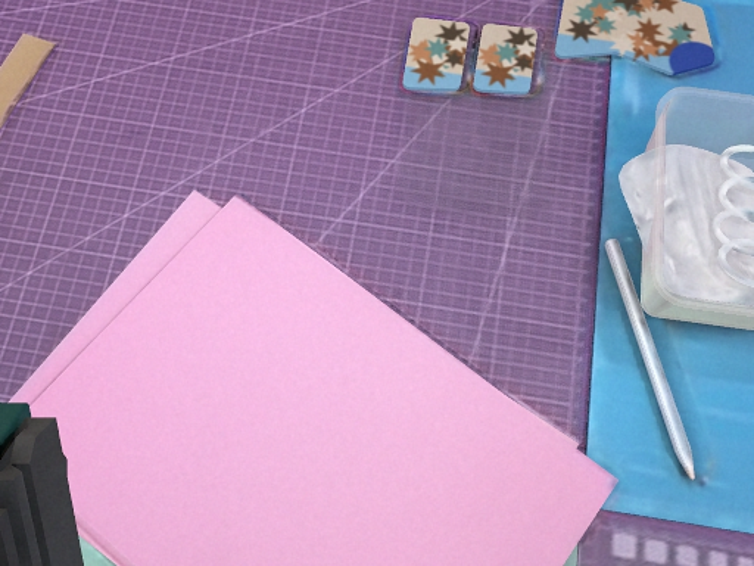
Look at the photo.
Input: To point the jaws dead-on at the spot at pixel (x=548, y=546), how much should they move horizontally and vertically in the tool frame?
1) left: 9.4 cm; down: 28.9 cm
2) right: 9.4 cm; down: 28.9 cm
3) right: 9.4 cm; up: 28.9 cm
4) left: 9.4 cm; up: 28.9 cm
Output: 2) right: 9.4 cm; down: 28.9 cm
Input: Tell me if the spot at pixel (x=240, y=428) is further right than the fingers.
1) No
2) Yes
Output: 1) No
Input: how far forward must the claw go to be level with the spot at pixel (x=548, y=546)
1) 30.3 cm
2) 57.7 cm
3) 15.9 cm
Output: 1) 30.3 cm
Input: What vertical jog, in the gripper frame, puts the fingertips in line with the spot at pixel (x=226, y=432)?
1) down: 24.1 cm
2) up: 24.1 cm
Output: 1) down: 24.1 cm
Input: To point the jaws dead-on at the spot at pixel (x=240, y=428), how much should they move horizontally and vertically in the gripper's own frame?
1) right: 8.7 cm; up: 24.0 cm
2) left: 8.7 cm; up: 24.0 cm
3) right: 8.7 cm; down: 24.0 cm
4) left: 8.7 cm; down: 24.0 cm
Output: 4) left: 8.7 cm; down: 24.0 cm
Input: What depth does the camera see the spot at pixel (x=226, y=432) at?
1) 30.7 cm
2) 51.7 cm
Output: 2) 51.7 cm
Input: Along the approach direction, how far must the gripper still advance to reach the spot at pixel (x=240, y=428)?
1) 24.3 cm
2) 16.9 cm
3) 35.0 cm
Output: 3) 35.0 cm
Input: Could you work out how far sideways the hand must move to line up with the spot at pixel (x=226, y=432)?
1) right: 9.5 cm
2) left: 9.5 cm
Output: 2) left: 9.5 cm
